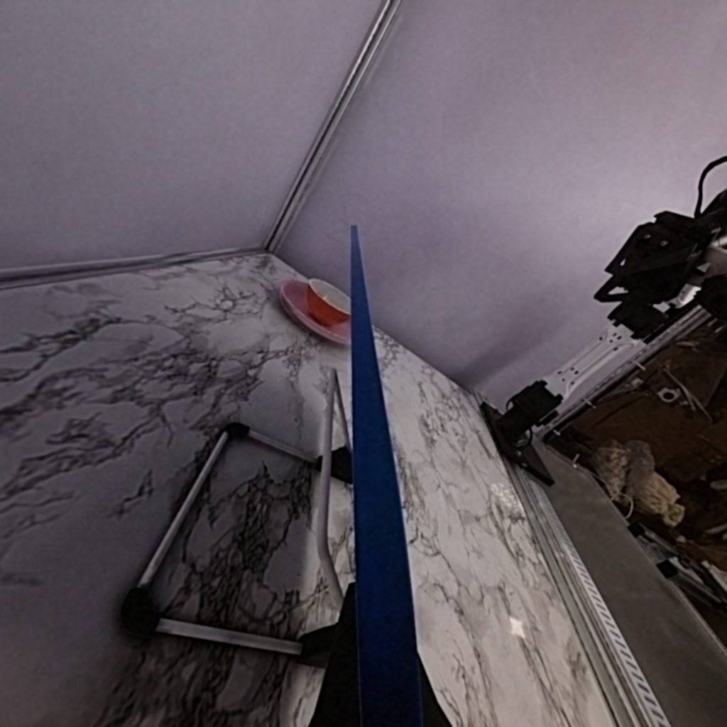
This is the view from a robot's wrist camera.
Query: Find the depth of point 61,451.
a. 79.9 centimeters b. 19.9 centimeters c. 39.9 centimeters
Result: b
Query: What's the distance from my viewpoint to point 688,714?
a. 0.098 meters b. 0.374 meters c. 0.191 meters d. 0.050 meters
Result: b
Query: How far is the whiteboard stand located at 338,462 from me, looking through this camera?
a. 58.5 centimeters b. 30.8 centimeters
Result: b
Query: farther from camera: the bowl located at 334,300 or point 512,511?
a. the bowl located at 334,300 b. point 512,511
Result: a
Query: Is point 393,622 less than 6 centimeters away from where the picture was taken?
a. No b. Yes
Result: b
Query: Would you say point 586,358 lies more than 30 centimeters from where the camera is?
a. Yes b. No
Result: a
